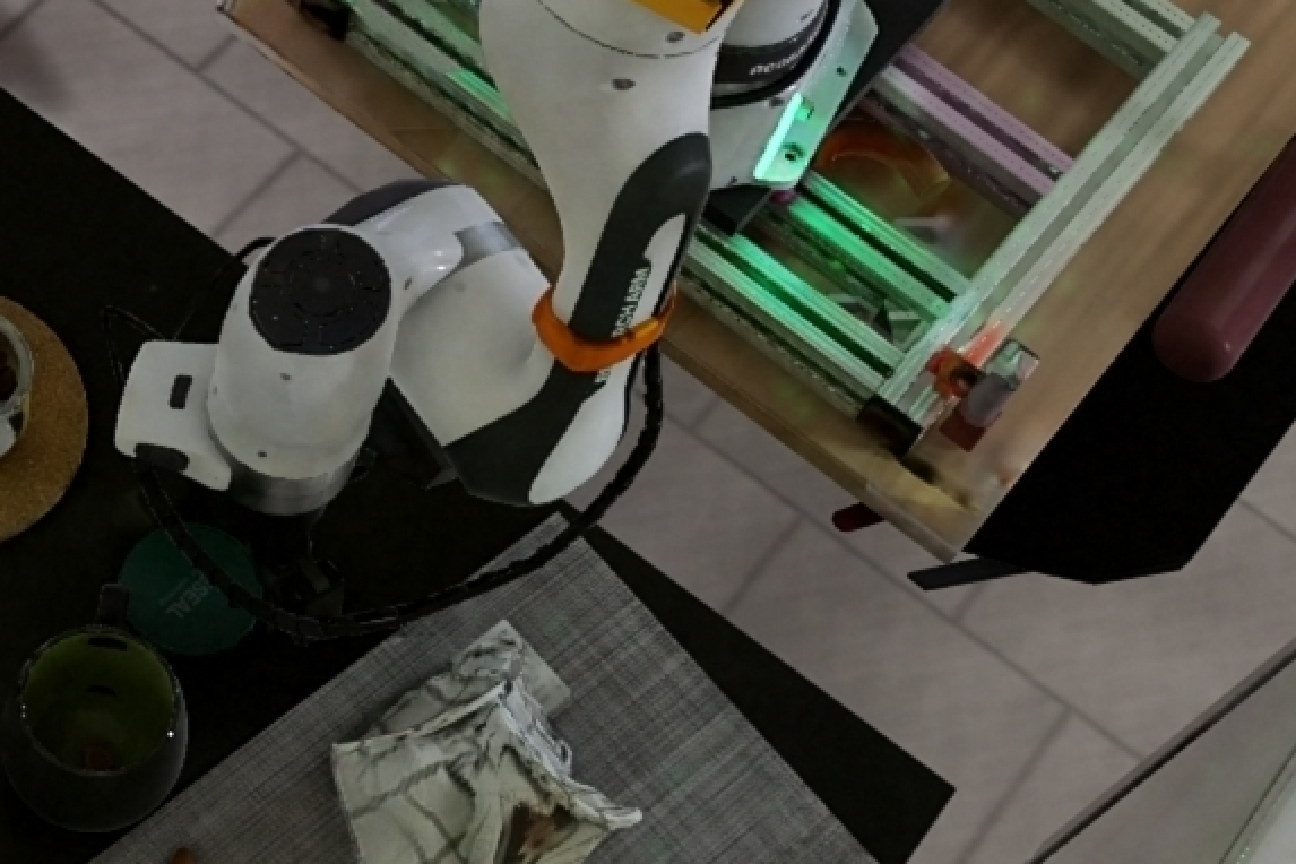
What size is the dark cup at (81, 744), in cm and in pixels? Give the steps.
True span ≈ 11.3 cm
Edge pixels: (25, 801), (166, 660)
Span in pixels = √((166 − 25)² + (801 − 660)²) = 199 px
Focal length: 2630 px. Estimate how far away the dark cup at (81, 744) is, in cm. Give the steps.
Depth = focal length × true span ÷ span in pixels = 2630 × 11.3 ÷ 199 = 149.3 cm
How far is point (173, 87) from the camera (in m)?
2.63
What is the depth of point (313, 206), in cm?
258.9
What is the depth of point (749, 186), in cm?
171.1
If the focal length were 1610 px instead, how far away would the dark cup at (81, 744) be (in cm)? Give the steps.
Depth = focal length × true span ÷ span in pixels = 1610 × 11.3 ÷ 199 = 91.4 cm
